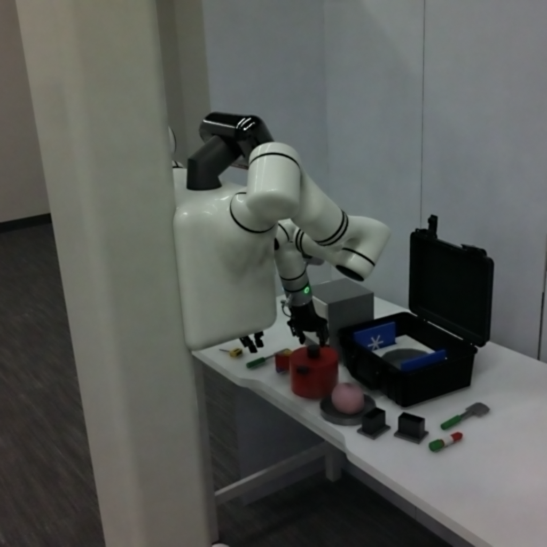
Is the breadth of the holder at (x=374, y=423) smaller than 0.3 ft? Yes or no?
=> yes
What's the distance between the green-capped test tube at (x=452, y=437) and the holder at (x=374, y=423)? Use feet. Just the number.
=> 0.5
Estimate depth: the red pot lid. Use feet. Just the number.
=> 5.4
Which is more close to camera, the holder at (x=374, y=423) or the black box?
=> holder
